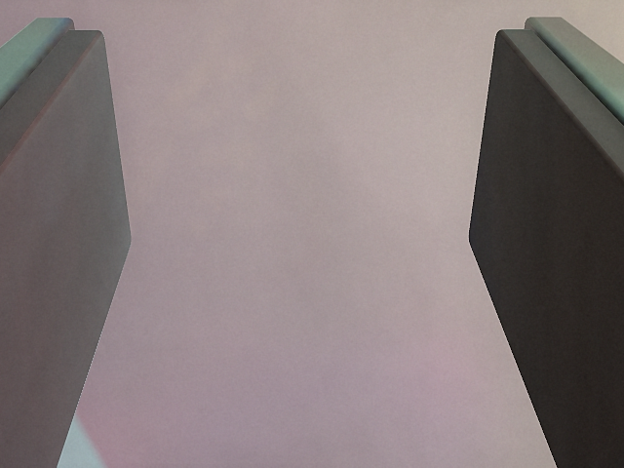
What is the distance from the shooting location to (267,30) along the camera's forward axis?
0.14m

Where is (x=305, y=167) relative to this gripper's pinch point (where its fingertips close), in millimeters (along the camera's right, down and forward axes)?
(0, -4, 68)

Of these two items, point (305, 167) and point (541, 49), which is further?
point (305, 167)

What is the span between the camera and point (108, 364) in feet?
0.48

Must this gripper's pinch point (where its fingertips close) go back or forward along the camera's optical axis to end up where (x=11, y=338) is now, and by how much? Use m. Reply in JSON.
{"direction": "back", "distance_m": 0.030}

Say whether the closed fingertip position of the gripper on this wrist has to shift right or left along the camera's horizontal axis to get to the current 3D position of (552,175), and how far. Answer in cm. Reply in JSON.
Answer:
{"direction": "right", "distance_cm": 1.9}

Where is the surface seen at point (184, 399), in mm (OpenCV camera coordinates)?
(-25, 33, 149)

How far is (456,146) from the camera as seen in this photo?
0.15 meters

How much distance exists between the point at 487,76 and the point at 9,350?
11.9 centimetres

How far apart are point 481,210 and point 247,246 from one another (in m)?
0.07

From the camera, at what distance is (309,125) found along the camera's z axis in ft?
0.47

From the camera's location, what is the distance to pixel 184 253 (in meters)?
0.14

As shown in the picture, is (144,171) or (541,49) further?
(144,171)

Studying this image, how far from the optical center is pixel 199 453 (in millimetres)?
152

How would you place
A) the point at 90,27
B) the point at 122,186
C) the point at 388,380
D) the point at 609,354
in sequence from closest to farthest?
the point at 609,354 < the point at 122,186 < the point at 90,27 < the point at 388,380

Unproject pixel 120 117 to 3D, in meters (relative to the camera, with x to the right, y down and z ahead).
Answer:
(-0.035, -0.021, 0.137)

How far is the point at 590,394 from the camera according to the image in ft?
0.16

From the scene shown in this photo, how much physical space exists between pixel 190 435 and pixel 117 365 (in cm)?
2.1

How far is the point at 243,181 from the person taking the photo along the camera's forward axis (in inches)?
5.61

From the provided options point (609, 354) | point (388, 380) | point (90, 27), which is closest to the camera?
point (609, 354)

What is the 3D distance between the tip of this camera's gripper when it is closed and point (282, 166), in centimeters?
6.7

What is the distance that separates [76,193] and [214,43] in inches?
3.26

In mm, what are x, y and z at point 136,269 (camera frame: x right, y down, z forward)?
(-33, 7, 143)

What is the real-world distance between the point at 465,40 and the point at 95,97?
9.5 cm

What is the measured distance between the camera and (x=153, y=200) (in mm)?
141

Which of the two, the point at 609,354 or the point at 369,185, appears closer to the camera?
the point at 609,354
